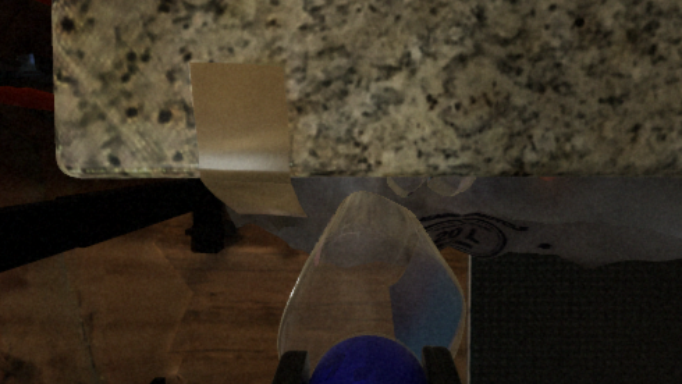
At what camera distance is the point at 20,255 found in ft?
1.53

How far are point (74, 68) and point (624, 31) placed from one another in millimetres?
288

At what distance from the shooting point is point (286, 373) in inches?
3.19

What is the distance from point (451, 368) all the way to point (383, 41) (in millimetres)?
149

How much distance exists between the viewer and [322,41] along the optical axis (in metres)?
0.17

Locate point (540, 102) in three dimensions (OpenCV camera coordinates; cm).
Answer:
(10.6, -4.8, 16.5)

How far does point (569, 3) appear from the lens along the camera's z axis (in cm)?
15.8

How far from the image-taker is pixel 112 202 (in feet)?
2.00

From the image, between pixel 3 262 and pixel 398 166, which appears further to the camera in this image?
pixel 3 262

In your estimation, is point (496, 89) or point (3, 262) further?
point (3, 262)

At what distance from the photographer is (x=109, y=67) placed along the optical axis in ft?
0.59

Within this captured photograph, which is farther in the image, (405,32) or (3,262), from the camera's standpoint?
(3,262)

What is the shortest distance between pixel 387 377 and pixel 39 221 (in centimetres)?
58.6

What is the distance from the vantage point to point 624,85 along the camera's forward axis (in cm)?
16.0

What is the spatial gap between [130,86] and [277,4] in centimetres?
8.9

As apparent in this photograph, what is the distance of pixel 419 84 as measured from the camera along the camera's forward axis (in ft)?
0.55

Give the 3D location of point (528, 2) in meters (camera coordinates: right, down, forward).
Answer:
(0.098, -0.099, 0.159)

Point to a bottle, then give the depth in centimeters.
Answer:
(395, 267), 10.8 centimeters
